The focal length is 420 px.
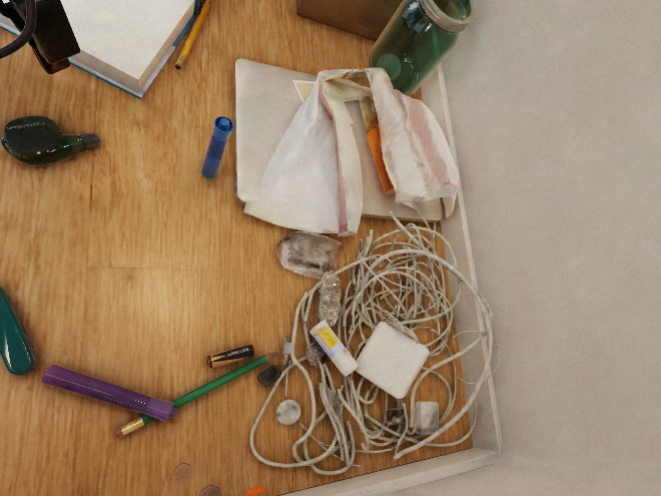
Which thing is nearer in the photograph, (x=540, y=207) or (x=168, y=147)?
(x=540, y=207)

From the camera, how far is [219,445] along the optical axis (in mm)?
469

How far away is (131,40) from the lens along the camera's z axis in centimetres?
54.1

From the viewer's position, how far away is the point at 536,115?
1.667 ft

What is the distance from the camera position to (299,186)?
0.56 metres

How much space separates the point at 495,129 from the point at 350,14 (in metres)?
0.30

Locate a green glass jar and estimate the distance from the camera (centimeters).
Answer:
(404, 35), 61.3 centimeters

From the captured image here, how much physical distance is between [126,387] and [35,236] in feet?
0.58

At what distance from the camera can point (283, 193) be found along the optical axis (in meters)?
0.56

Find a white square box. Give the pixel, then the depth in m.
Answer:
[388, 369], 0.509 m

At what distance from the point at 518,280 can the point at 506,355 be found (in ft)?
0.34

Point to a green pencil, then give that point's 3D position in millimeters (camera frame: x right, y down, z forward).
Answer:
(226, 378), at (-111, 145, 485)

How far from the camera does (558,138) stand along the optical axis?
0.47 meters

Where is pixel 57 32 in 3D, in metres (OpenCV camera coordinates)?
(-0.208, -0.167, 0.367)

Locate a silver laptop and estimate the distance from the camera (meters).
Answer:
(284,92), 0.618 meters

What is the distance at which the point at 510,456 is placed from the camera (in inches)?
20.15

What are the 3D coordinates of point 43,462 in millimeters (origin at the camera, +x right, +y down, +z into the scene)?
(-257, 196, 417)

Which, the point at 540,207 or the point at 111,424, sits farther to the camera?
the point at 540,207

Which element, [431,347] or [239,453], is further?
[431,347]

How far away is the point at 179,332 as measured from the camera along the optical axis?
49.0cm

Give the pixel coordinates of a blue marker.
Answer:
(212, 150)

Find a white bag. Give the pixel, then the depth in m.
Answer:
(335, 207), 0.566 m

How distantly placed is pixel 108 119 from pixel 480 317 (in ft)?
1.74
